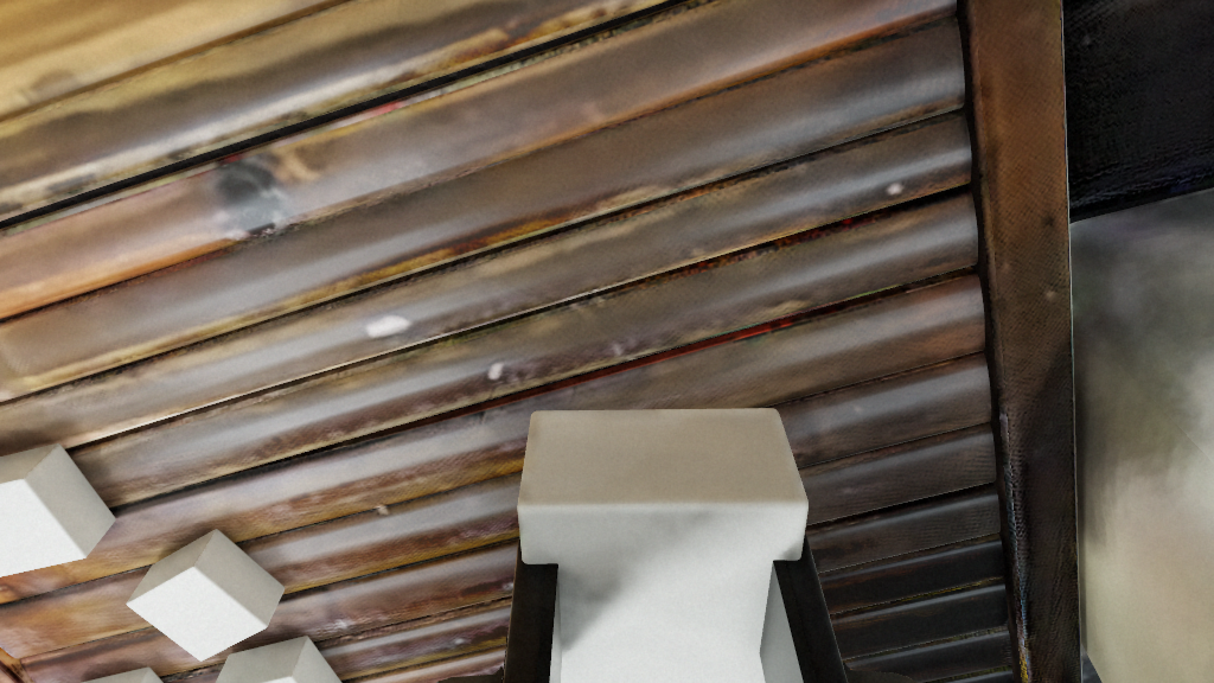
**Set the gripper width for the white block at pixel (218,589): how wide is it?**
58 mm

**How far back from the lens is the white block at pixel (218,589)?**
355 mm

